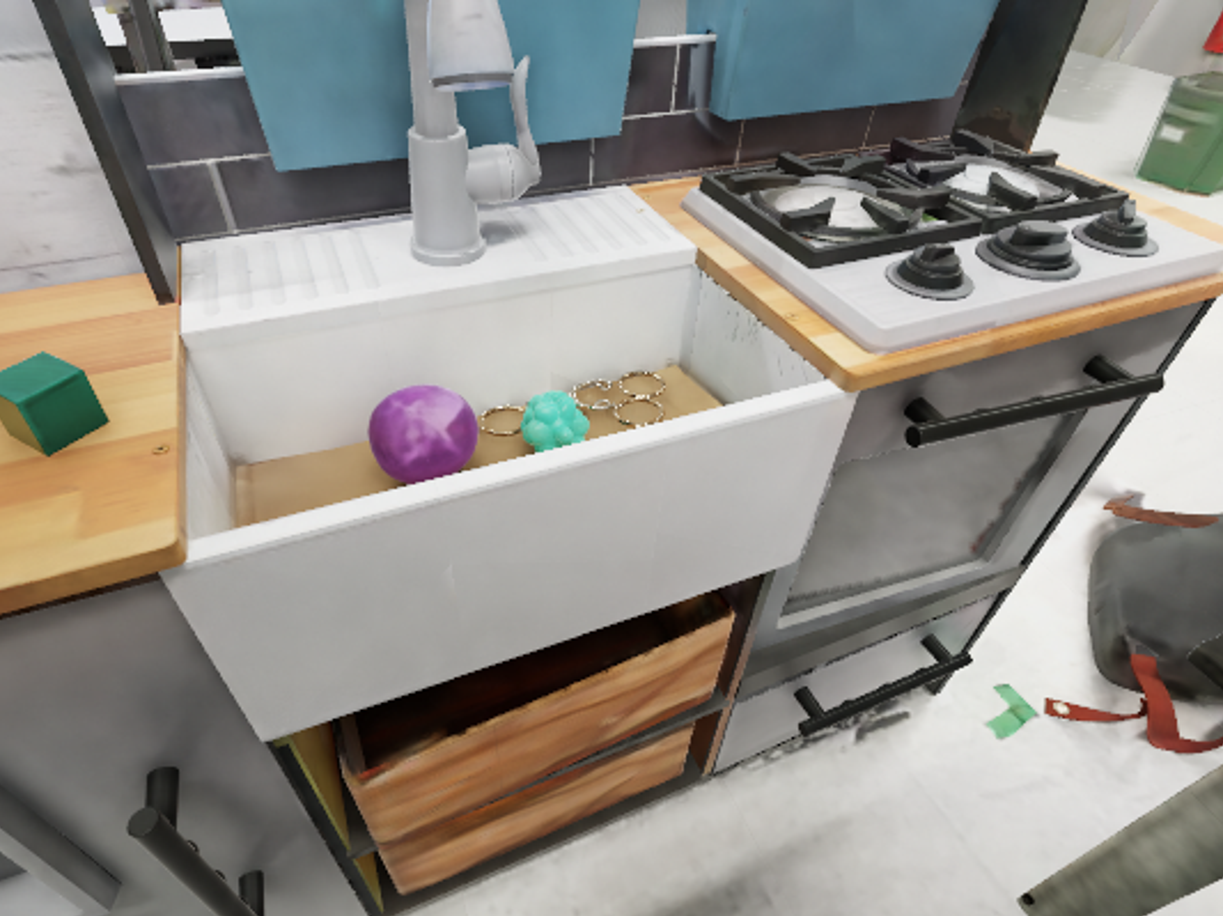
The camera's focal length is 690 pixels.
As seen in the photo, which lies farther from the camera: the green cube or the purple ball? Answer in a sentence.

When the green cube and the purple ball are compared by camera distance, the farther is the purple ball.

Camera-to-stove knob at (935,260) range in mm? Answer in a sentence.

The photo places the stove knob at (935,260) at a depth of 399 mm.

the green cube how wide
Report lengths in mm. Tell me briefly.

The green cube measures 43 mm across.

